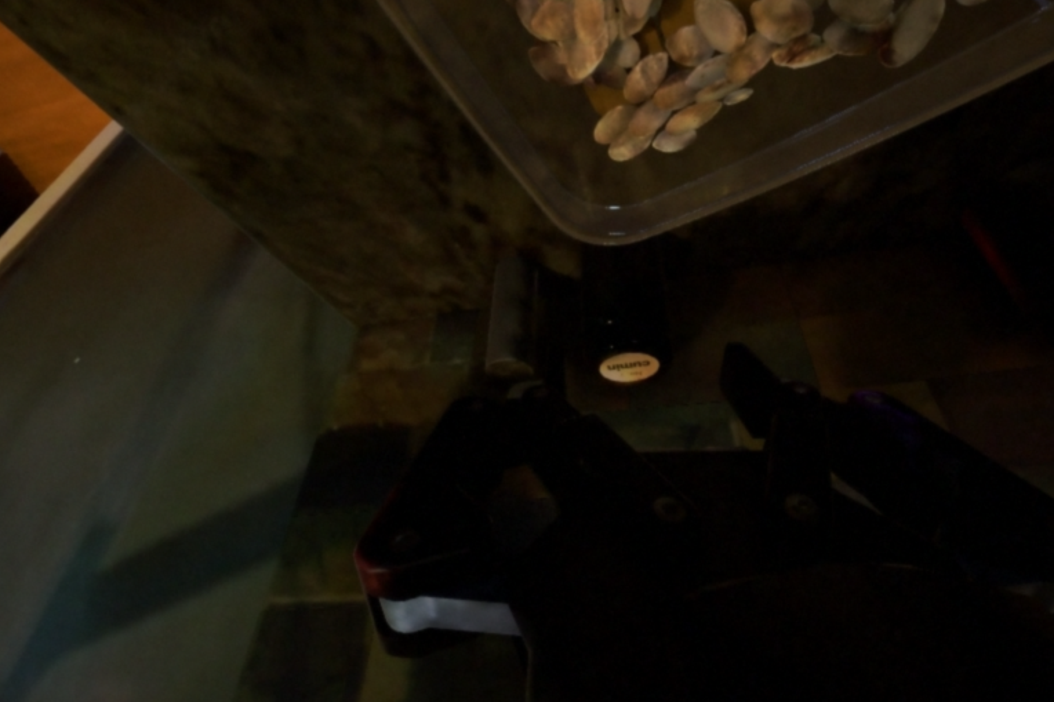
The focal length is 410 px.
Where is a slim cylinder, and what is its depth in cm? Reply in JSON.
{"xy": [512, 331], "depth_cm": 23.2}
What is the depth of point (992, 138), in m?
0.200
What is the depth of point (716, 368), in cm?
24.3
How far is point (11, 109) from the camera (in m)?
1.030
